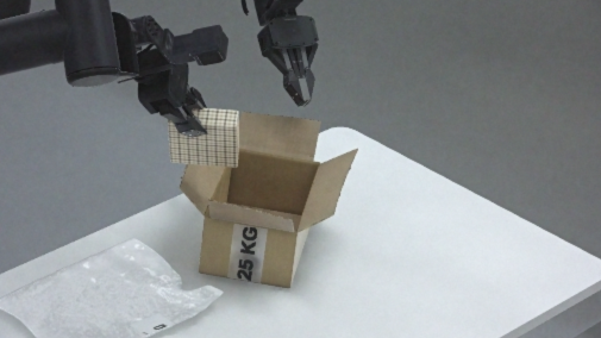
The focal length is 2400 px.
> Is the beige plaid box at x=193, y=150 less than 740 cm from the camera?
Yes.
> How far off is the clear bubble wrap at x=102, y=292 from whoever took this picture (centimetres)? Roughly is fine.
355
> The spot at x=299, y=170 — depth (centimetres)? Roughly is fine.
379
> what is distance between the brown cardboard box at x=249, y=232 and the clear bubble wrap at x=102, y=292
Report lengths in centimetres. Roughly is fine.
24
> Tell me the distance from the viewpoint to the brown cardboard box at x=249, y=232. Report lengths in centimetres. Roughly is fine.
360
